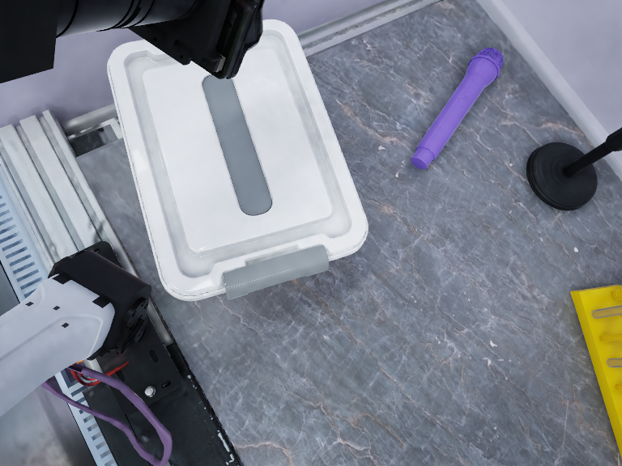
### Estimate the camera's range to the plastic bin at pixel x=256, y=271. Tell me briefly.
Looks like 43.9 cm.

### Checking: how far is the spot at x=288, y=311 from my camera right now? Tell me briefly.
58.8 cm from the camera.

### Please tell me the depth of the black stand at pixel x=574, y=169 as seen from the camera. Tell me briefly.
Roughly 67.0 cm from the viewpoint.

### If I'm looking through this camera, how far away is the purple toy microphone at pixel x=443, y=124? Tell me briefly.
Roughly 66.6 cm from the viewpoint.

### Measure the black stand at pixel x=574, y=169 to the plastic bin at pixel x=256, y=271, straight line. Tell me briefly.
About 51.3 cm apart.

